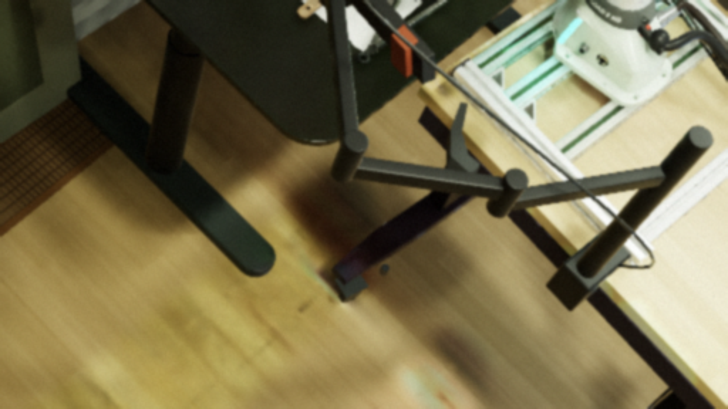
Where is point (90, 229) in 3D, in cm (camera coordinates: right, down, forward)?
(-57.2, 5.2, 284.8)

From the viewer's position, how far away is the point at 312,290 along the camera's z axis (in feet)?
9.518

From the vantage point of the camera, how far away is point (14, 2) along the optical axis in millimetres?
2664

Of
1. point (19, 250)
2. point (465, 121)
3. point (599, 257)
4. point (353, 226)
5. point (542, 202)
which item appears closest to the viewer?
point (542, 202)

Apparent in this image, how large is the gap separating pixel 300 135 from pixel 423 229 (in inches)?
28.98

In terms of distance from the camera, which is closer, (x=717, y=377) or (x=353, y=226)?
(x=717, y=377)

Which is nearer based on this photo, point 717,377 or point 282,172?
point 717,377

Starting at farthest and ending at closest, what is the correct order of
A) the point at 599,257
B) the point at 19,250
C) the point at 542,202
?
the point at 19,250 > the point at 599,257 > the point at 542,202

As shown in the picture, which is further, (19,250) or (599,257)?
(19,250)

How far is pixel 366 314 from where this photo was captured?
2.904 m

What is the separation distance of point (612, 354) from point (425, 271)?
1.473ft

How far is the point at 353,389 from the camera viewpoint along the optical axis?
110.83 inches

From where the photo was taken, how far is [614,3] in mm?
2180

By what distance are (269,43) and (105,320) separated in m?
0.786

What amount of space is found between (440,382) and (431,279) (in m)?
0.241

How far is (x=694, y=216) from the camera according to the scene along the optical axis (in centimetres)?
225.1

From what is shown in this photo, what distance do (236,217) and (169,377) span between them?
0.380 m

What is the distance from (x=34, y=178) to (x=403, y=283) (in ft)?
2.676

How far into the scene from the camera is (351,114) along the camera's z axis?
5.534ft

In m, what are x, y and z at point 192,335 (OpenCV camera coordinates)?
(-0.351, 0.269, 2.789)

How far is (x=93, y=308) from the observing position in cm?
276.6

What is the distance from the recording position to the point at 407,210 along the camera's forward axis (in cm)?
290.2

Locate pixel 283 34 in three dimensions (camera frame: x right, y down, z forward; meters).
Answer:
(-0.135, -0.286, 2.296)
